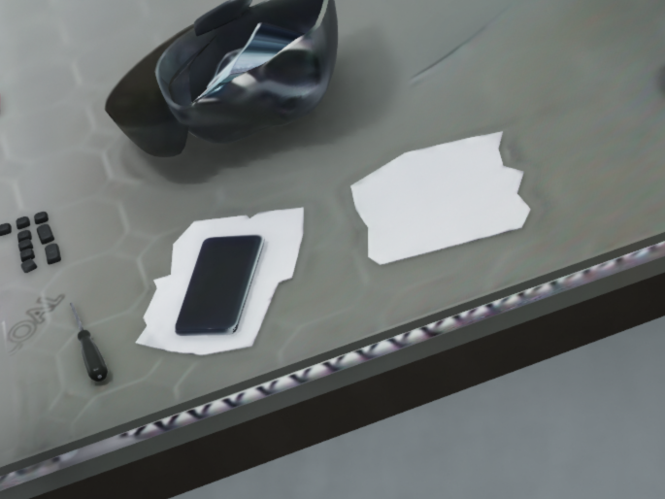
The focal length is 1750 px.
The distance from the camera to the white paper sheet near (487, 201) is 216 centimetres.
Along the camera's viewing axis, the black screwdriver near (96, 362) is 206 centimetres out.
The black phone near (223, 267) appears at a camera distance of 216 centimetres.
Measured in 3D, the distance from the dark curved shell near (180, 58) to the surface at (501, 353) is 64 centimetres.
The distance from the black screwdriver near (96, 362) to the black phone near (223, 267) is 21 centimetres.
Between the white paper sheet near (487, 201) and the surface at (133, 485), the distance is 71 centimetres.
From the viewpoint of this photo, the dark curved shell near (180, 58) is 238 centimetres away.
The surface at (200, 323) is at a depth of 209 centimetres.
